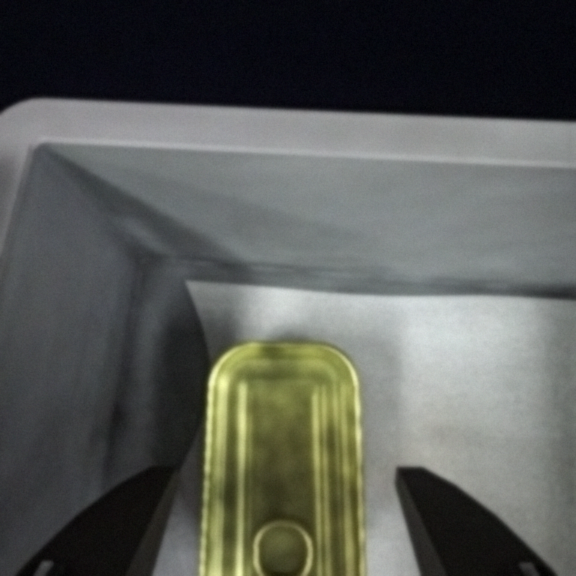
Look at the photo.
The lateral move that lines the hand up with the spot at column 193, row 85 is 6 centimetres to the left.
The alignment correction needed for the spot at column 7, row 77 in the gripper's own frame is 17 centimetres to the left and 15 centimetres up.
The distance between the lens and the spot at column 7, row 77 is 25 centimetres.
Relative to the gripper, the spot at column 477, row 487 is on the right.
